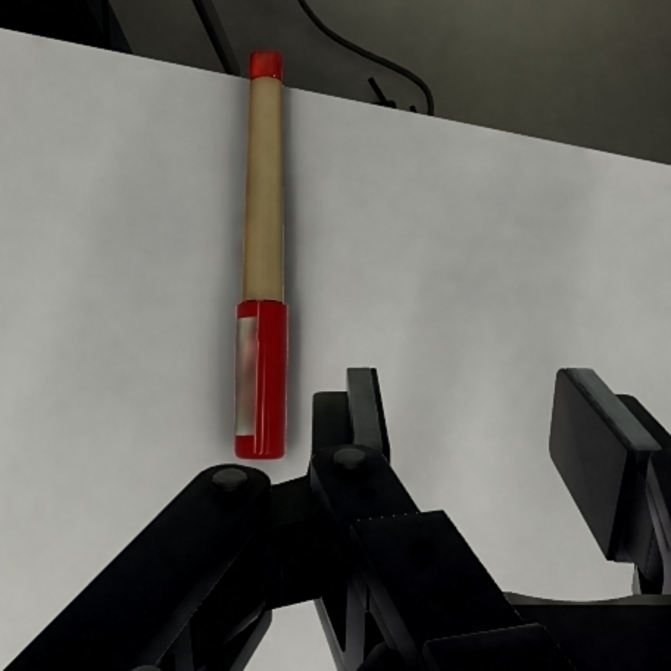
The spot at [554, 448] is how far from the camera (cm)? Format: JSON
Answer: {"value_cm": 16.8}
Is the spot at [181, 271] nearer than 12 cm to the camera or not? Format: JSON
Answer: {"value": false}
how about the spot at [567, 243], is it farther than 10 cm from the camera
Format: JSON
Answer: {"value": true}
